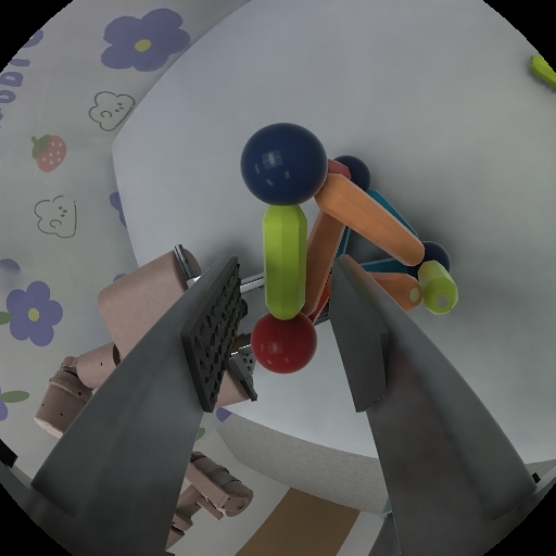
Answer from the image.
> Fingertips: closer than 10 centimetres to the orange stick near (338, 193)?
Yes
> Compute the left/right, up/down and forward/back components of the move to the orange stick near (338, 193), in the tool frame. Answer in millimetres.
Right 21 millimetres / up 35 millimetres / forward 13 millimetres
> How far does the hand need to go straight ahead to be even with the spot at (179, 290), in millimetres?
About 66 millimetres
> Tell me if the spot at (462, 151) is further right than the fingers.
Yes
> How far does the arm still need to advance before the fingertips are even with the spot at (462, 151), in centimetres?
About 5.6 centimetres
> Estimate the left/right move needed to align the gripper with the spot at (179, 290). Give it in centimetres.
Left 7.8 centimetres
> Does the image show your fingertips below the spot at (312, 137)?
Yes
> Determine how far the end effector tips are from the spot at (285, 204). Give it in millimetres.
About 31 millimetres
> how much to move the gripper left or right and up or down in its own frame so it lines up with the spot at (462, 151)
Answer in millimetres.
Right 121 millimetres / up 76 millimetres
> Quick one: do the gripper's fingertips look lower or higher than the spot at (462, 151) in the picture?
Lower
